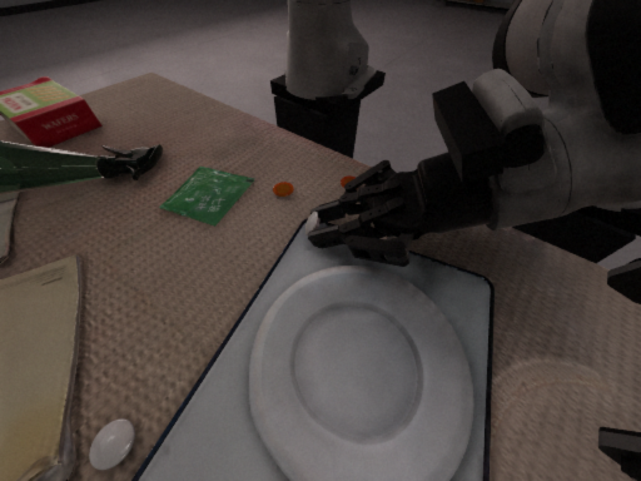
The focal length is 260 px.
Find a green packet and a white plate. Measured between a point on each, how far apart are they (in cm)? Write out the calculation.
Green packet: at (198, 202), depth ≈ 34.3 cm
White plate: at (372, 390), depth ≈ 21.2 cm
Difference in the image plane ≈ 27.2 cm
Depth difference = 34.3 - 21.2 = 13.1 cm
Total distance = √(difference in the image plane² + depth difference²) = √(27.2² + 13.1²) = 30.2 cm
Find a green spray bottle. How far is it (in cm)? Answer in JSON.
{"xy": [35, 165], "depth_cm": 32.5}
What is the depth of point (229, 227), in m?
0.326
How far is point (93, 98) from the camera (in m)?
0.535
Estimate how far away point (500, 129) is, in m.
0.166
